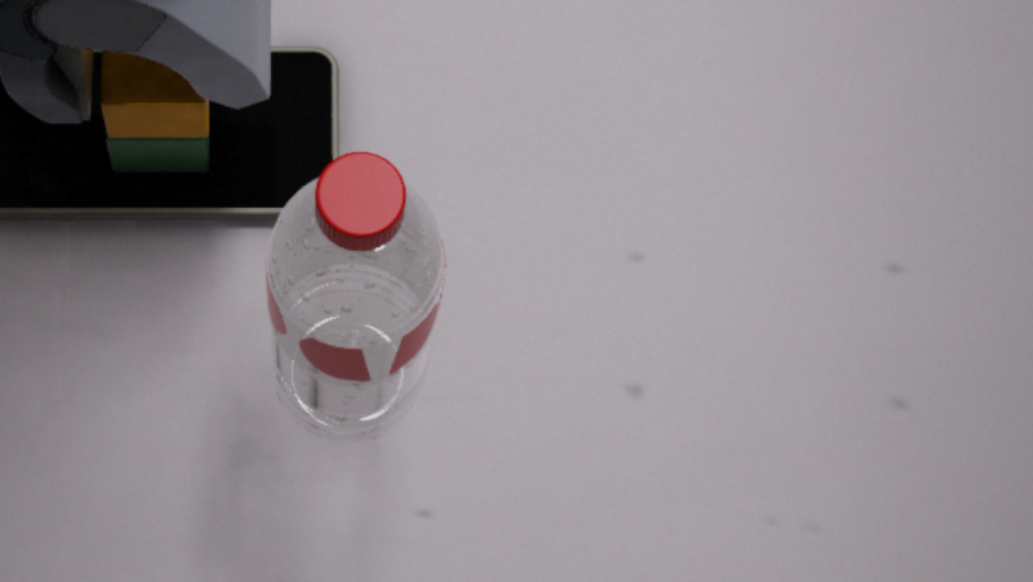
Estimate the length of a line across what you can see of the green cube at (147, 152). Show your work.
True span ≈ 4.0 cm
Edges: (109, 152), (208, 152)
Span in the image = 208 - 109 = 99 px
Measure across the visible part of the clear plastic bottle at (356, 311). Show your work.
True span ≈ 6.1 cm
Edges: (267, 305), (436, 317)
Span in the image = sqrt((436 - 267)^2 + (317 - 305)^2) = 169 px
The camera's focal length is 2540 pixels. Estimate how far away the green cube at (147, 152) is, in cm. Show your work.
Distance = focal length * true span / span in the image = 2540 * 4.0 / 99 = 102.6 cm
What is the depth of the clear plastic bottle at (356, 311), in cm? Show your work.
Distance = focal length * true span / span in the image = 2540 * 6.1 / 169 = 91.7 cm
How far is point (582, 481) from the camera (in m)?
1.042
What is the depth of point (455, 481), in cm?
104.0
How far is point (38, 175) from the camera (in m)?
1.063
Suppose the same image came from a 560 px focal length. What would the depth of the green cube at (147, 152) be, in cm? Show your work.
Distance = focal length * true span / span in the image = 560 * 4.0 / 99 = 22.6 cm
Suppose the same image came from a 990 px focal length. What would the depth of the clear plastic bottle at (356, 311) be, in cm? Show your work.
Distance = focal length * true span / span in the image = 990 * 6.1 / 169 = 35.7 cm
